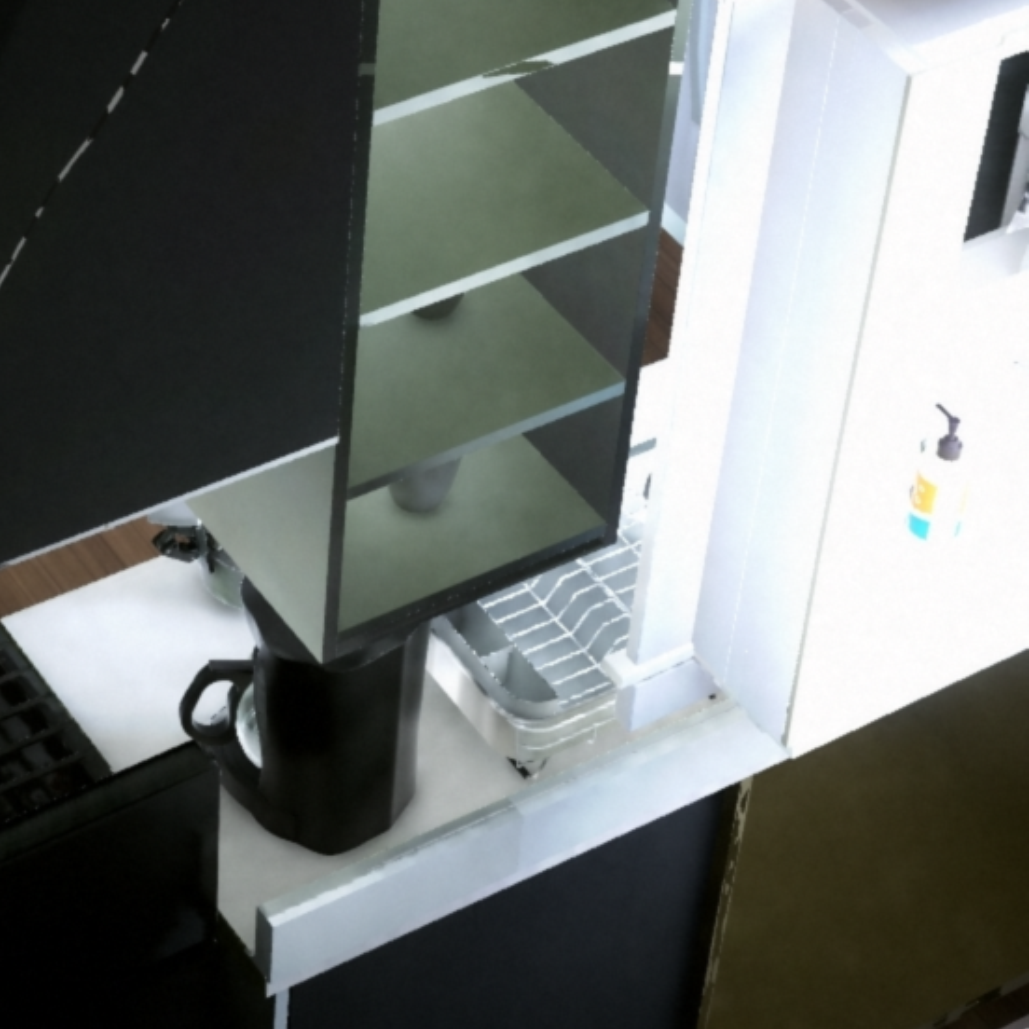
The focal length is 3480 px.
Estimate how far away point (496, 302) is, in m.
3.658
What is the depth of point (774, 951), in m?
4.994
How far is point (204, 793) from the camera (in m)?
3.755
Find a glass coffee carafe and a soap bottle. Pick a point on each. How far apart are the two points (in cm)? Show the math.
Glass coffee carafe: pixel (243, 727), depth ≈ 401.0 cm
Soap bottle: pixel (946, 511), depth ≈ 403.1 cm
Offset across the image ≈ 85.0 cm
Depth offset = 403.1 - 401.0 = 2.1 cm
Straight-line distance = sqrt(offset across the image^2 + depth offset^2) = sqrt(85.0^2 + 2.1^2) = 85.0 cm
